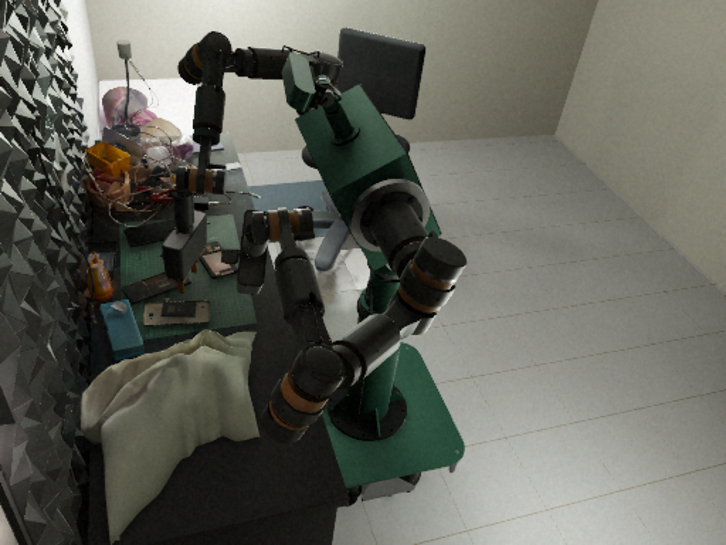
The range from the camera to the yellow box at (114,165) is 1.78 m.
Of the phone back cover at (156,310) and the off-white cloth at (176,419), the more distant from the viewpoint is the phone back cover.
The range from the camera to the blue plastic case at (125,321) is 1.42 m.
From where the picture was taken, the spot at pixel (58,215) is about 1.27 m away.
Checking the spot at pixel (151,375) against the spot at pixel (264,239), the farther from the camera turns out to be the spot at pixel (151,375).
